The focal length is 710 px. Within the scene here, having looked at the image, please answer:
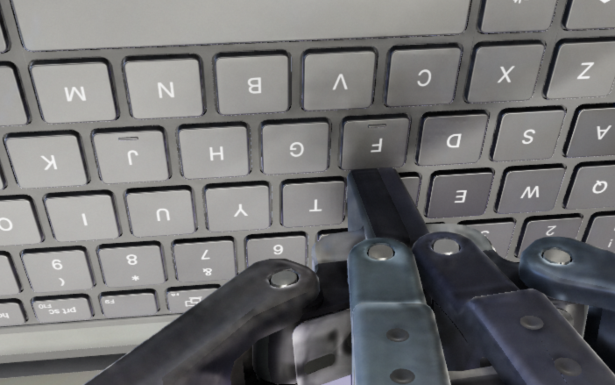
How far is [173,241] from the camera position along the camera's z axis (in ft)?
0.60

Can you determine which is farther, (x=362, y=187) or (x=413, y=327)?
(x=362, y=187)

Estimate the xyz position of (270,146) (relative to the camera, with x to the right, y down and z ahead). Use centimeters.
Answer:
(-0.9, -1.1, 16.6)

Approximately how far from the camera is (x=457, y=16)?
150 millimetres

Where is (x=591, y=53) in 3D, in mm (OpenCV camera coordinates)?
(64, -31, 160)

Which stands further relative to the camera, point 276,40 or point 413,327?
point 276,40

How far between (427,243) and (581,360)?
0.04 meters

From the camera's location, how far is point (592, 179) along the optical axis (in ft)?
0.61

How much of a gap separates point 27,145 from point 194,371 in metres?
0.08

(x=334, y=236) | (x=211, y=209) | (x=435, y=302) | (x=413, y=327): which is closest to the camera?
(x=413, y=327)

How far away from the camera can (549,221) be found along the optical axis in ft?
0.63

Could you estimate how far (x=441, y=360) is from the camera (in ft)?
0.31

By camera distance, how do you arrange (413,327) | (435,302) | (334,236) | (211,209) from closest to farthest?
(413,327) < (435,302) < (334,236) < (211,209)

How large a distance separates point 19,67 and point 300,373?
0.280ft

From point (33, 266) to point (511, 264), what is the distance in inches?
4.69

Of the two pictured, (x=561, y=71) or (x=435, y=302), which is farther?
(x=561, y=71)

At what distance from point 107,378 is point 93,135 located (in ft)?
0.24

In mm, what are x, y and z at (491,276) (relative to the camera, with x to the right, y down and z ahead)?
(31, 14, 119)

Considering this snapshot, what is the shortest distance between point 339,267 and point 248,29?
0.05 m

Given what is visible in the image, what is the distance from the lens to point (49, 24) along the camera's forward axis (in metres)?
0.14

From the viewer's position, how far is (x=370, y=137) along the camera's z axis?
0.17m

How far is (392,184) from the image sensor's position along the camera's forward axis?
160 mm

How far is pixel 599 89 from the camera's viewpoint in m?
0.17
